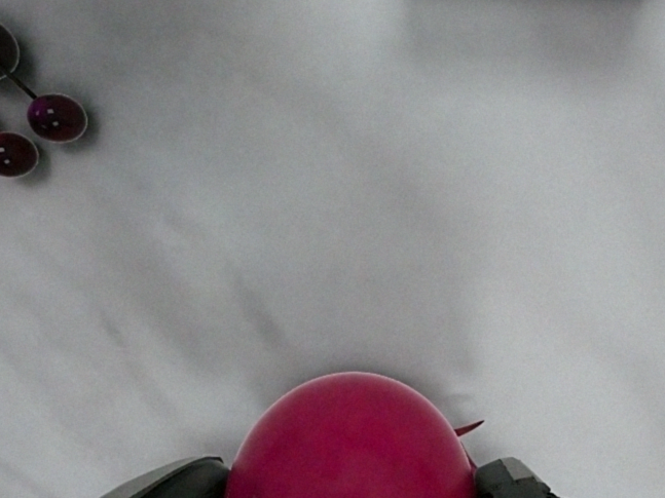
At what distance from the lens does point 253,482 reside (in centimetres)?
13.9

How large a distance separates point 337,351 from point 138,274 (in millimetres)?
83

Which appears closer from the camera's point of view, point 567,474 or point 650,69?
point 650,69

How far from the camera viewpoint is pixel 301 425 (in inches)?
5.52

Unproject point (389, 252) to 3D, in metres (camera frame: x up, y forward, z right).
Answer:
(-0.001, 0.182, 0.022)

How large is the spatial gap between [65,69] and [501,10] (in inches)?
6.01

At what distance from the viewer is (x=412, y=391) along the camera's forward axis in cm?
15.8

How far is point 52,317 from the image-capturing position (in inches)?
8.26

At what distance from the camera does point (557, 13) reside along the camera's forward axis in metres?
0.151

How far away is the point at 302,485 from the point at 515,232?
0.358 ft

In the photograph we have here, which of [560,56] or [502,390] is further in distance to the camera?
[502,390]

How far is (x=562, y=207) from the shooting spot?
16.8 cm

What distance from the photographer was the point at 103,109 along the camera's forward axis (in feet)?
0.601

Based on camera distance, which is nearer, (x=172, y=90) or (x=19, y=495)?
(x=172, y=90)

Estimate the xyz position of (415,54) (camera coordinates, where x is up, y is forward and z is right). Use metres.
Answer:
(0.066, 0.162, 0.029)

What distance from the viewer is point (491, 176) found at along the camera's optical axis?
0.554 ft

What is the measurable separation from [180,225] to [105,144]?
0.039m

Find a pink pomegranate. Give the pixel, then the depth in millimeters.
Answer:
(341,471), 128 millimeters
